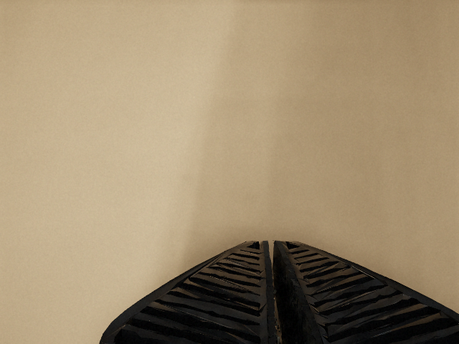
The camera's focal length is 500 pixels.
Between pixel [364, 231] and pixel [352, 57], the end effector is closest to pixel [364, 231].
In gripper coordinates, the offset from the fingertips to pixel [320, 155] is 1.6 centimetres right, 1.6 centimetres up and 2.7 centimetres forward.
